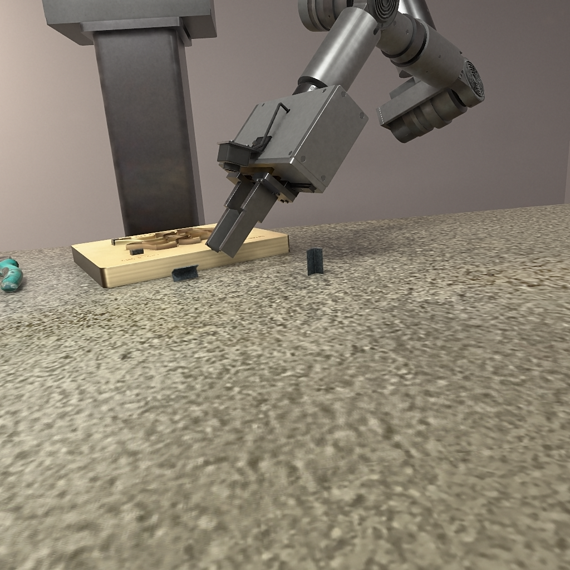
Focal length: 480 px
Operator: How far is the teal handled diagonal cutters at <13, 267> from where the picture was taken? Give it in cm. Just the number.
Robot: 50.2
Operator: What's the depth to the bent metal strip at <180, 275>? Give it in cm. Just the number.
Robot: 45.7
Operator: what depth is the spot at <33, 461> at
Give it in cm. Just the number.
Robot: 19.3
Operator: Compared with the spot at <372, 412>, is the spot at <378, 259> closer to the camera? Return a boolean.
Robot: False
